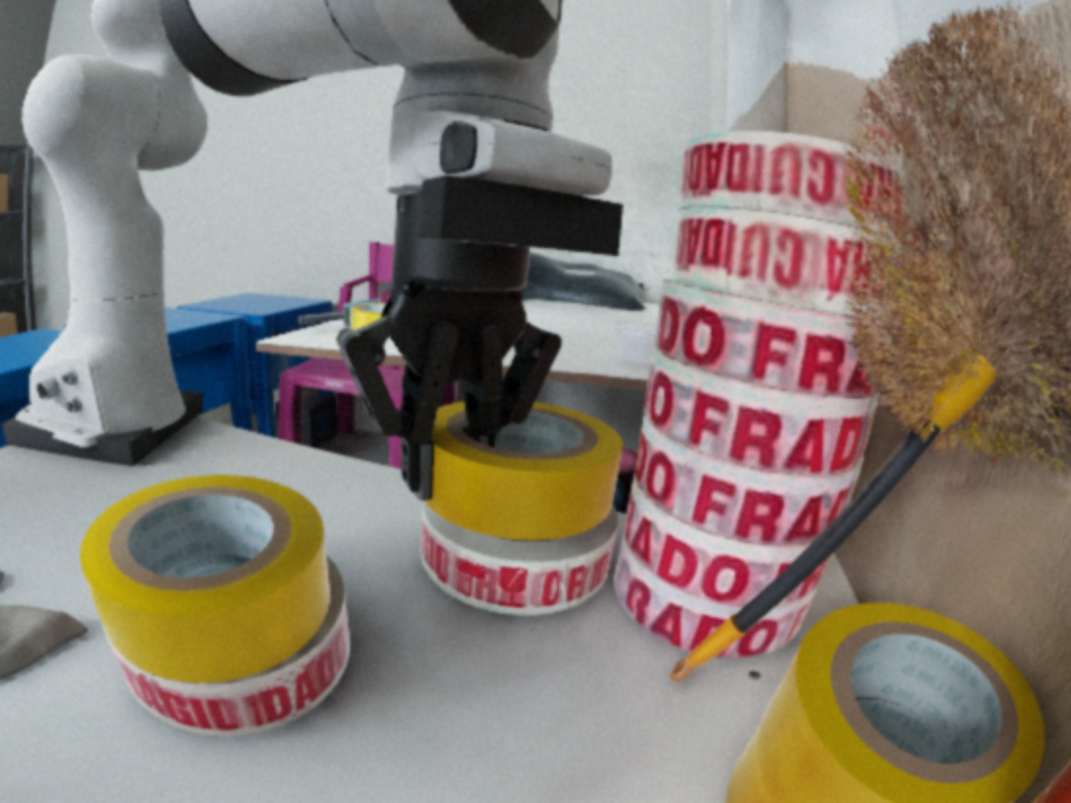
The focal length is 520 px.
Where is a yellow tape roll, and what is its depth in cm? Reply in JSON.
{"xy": [561, 483], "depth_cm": 27.4}
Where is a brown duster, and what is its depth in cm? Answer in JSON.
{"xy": [1054, 235], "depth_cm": 11.0}
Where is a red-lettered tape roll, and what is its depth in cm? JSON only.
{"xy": [276, 686], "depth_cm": 19.7}
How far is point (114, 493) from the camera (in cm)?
38.0
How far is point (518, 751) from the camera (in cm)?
20.7
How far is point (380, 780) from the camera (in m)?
0.183
